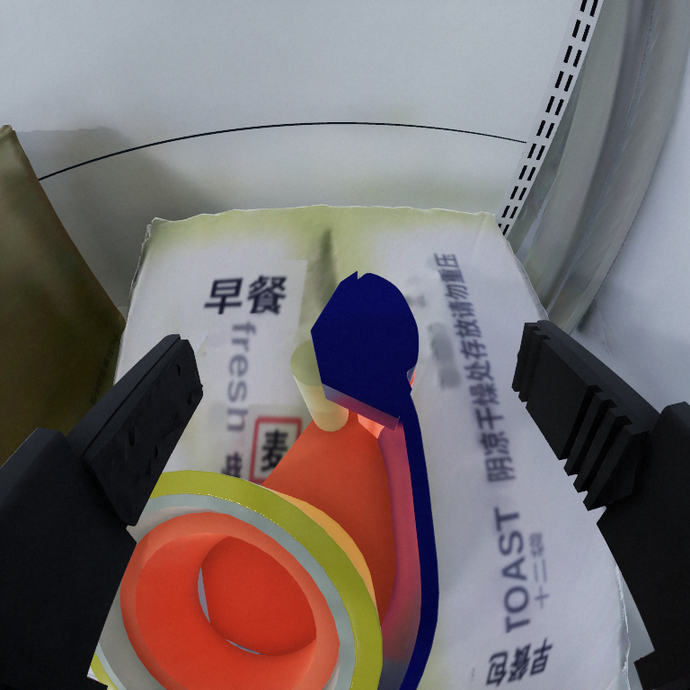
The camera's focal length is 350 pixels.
Q: Between the surface at column 486, row 276 and the surface at column 517, row 375, which is nearer the lens?
A: It looks like the surface at column 517, row 375 is nearer.
Q: What is the Euclidean distance between the surface at column 517, row 375 and the surface at column 248, row 688? Answer in centimetres.
A: Around 12.9 cm, point to point.
Q: What's the depth of the surface at column 546, row 213 in this frame? Answer in centimetres.
A: Depth: 34.6 cm.
Q: What's the depth of the surface at column 248, row 688 in this frame? Answer in centimetres.
A: 7.1 cm from the camera.
Q: Does the surface at column 372, row 620 appear deeper in the image than the surface at column 286, row 217?
A: Nope
